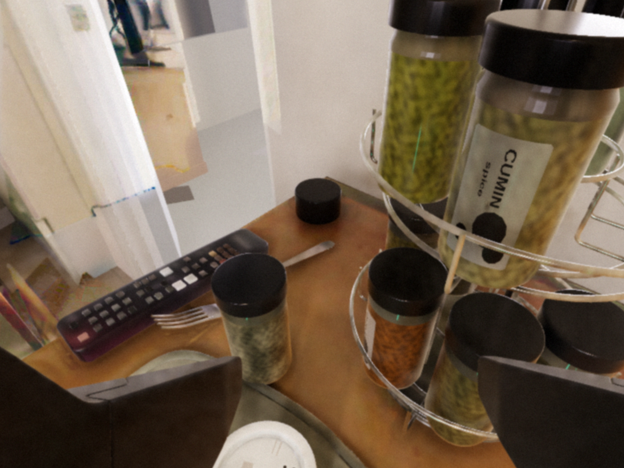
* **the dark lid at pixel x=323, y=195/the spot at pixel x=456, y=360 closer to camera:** spot at pixel x=456, y=360
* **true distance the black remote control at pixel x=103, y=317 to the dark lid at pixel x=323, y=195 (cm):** 23.1
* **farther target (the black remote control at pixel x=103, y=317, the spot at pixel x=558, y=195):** black remote control at pixel x=103, y=317
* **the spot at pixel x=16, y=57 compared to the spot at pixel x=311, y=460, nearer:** spot at pixel x=311, y=460
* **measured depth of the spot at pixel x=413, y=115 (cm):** 16.7
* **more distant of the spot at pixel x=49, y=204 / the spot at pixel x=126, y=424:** spot at pixel x=49, y=204
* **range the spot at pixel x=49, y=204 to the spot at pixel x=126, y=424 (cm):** 159.6
